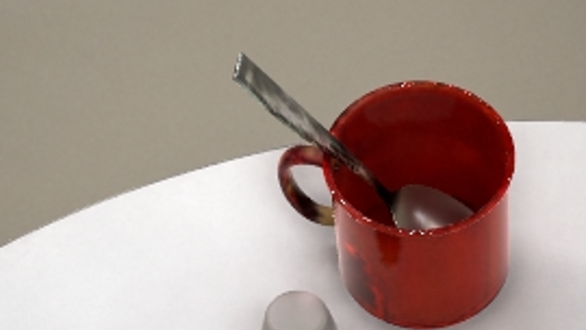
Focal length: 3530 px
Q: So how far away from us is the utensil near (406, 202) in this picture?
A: In camera coordinates, the utensil near (406, 202) has a depth of 162 cm.
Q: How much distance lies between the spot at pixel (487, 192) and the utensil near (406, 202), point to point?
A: The distance from the spot at pixel (487, 192) to the utensil near (406, 202) is 4 cm.
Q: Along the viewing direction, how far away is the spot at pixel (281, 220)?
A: The depth of the spot at pixel (281, 220) is 166 cm.
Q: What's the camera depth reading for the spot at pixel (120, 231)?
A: The spot at pixel (120, 231) lies at roughly 166 cm from the camera.
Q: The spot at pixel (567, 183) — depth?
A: From the lens, the spot at pixel (567, 183) is about 166 cm away.
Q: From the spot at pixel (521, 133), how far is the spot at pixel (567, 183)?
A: Measured point to point, the spot at pixel (521, 133) and the spot at pixel (567, 183) are 4 cm apart.
